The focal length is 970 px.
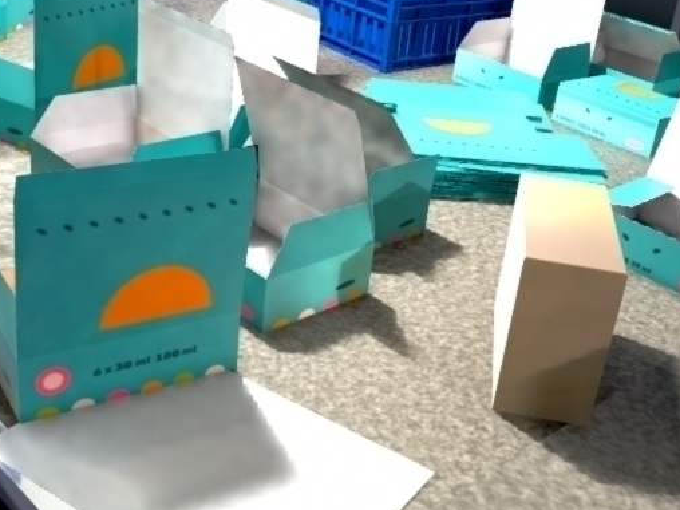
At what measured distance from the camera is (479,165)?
1.308 meters

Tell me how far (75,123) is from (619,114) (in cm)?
85.6

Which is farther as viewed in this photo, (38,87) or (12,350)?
(38,87)

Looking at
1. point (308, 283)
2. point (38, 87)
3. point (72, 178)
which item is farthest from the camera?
point (38, 87)

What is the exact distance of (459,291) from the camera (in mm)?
1087

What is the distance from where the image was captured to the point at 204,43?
3.713 ft

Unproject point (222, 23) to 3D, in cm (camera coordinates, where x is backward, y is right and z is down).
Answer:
(-169.1, -20.3, -40.2)

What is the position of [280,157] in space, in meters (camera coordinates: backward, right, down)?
(-1.091, -0.066, -0.110)

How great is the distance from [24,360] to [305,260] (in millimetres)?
292

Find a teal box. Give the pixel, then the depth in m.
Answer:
(118,281), 0.790 m

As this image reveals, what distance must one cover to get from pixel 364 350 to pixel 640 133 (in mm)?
796

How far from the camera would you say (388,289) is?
107.3cm

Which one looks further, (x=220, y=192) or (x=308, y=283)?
(x=308, y=283)

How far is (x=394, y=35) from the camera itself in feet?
5.779

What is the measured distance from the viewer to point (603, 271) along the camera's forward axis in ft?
2.671

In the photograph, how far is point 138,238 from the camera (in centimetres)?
77.7

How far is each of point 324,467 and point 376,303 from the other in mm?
279

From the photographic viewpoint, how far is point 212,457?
797 millimetres
